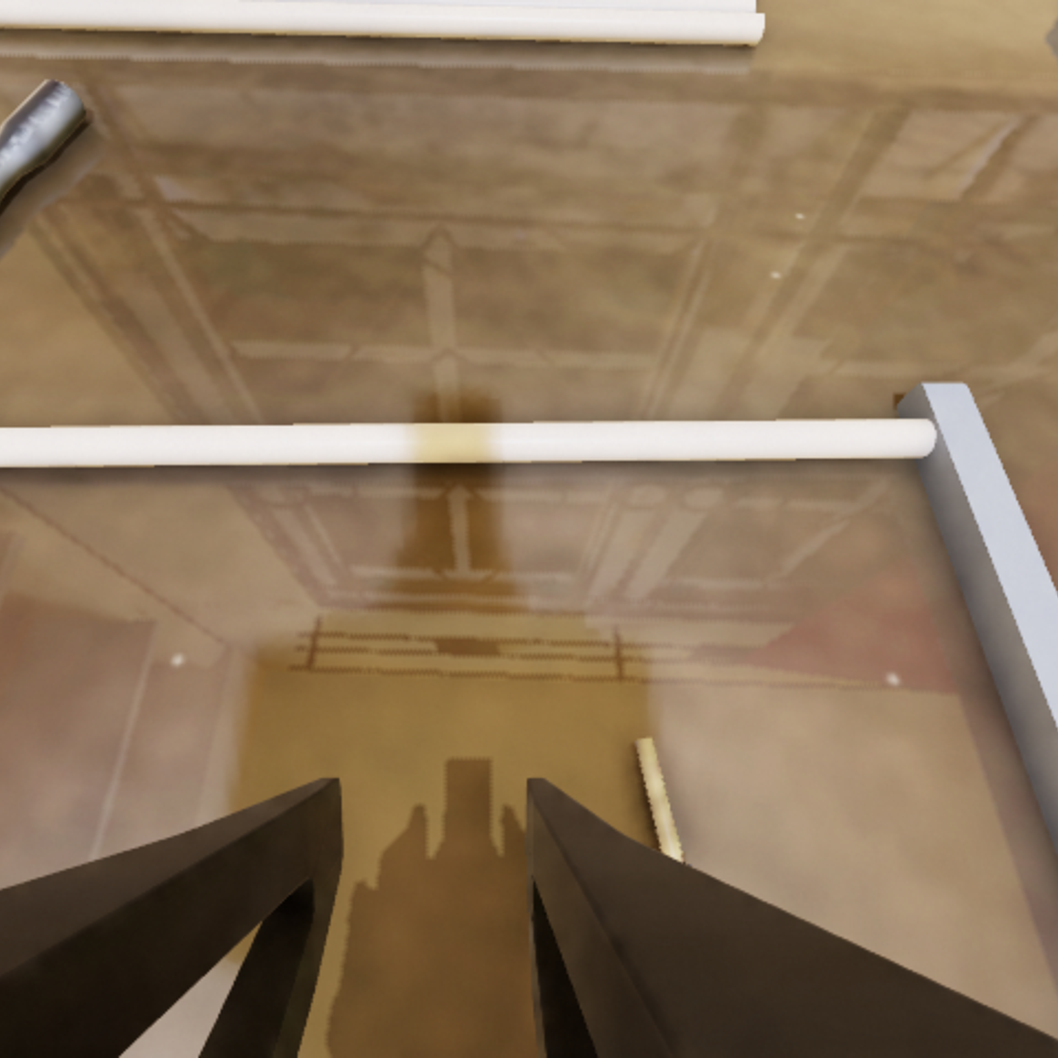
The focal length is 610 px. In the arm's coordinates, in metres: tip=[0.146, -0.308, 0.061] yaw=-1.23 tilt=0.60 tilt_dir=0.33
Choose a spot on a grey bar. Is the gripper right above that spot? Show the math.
Grey bar: pixel (1015, 633)
Spot straight below the gripper: (454, 820)
Offset right in the image ~ 0.146 m
Offset up in the image ~ 0.045 m
Image right, in the arm's axes = (cos(yaw), sin(yaw)) = (cos(-1.23), sin(-1.23)) = (0.334, -0.942)
Image up, in the arm's axes = (-sin(yaw), cos(yaw)) = (0.942, 0.334)
Move = offset right * image right + offset up * image up = 0.146 * (0.334, -0.942) + 0.045 * (0.942, 0.334) = (0.091, -0.123) m
Goal = tip + move = (0.146, -0.308) + (0.091, -0.123) = (0.237, -0.431) m
Length of the move = sqrt(0.091**2 + (-0.123)**2) = 0.153 m
Lined up (within 0.02 m)? 0.153 >= 0.02, so no
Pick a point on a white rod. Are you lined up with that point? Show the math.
White rod: pixel (836, 435)
Spot straight below the gripper: (454, 820)
Offset right in the image ~ 0.115 m
Offset up in the image ~ 0.108 m
Image right, in the arm's axes = (cos(yaw), sin(yaw)) = (cos(-1.23), sin(-1.23)) = (0.334, -0.942)
Image up, in the arm's axes = (-sin(yaw), cos(yaw)) = (0.942, 0.334)
Move = offset right * image right + offset up * image up = 0.115 * (0.334, -0.942) + 0.108 * (0.942, 0.334) = (0.140, -0.072) m
Goal = tip + move = (0.146, -0.308) + (0.140, -0.072) = (0.286, -0.380) m
Length of the move = sqrt(0.140**2 + (-0.072)**2) = 0.157 m
Lined up (within 0.02 m)? 0.157 >= 0.02, so no
